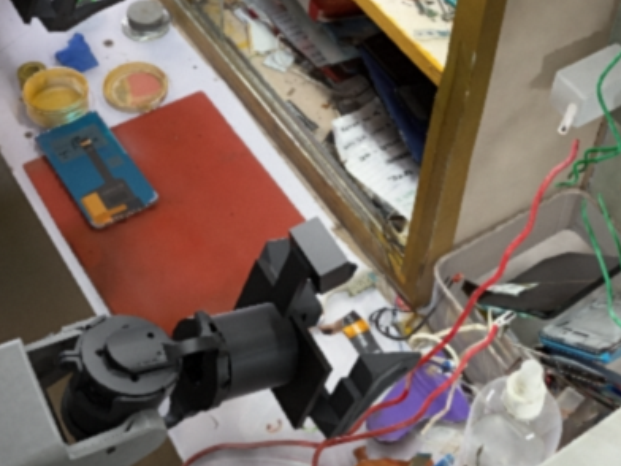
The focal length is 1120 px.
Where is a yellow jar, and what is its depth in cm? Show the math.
Pixel: (54, 84)
Edge pixels: (25, 106), (88, 85)
Apparent span = sqrt((88 - 25)^2 + (106 - 85)^2) = 66 px
Physical span: about 6.6 cm
Distance = focal length * physical span / apparent span = 1120 * 6.6 / 66 = 112.0 cm
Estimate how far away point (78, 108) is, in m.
1.121
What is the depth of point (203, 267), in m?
1.023
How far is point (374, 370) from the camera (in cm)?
75.8
